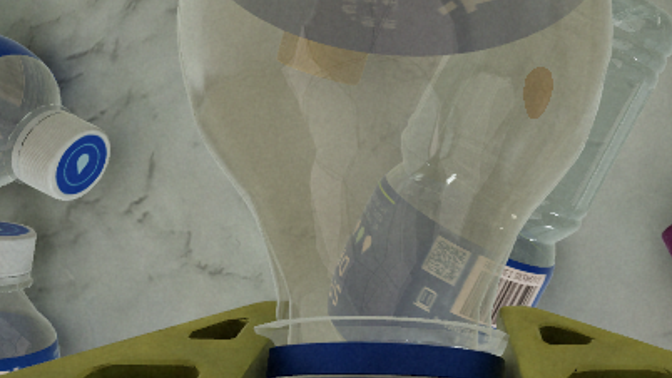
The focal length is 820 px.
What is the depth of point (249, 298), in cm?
32.6
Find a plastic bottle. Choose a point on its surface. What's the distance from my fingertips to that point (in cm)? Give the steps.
Where the fingertips would meet: pixel (389, 344), depth ≈ 10.5 cm
Plastic bottle: pixel (325, 94), depth ≈ 8.4 cm
Ahead = object depth - fingertip depth = 8.4 - 10.5 = -2.1 cm
Right of the fingertips ≈ -0.5 cm
Down from the fingertips ≈ -3.1 cm
Straight-line distance = √(ahead² + right² + down²) = √((-2.1)² + (-0.5)² + (-3.1)²) = 3.8 cm
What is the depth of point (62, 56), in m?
0.36
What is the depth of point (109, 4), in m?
0.35
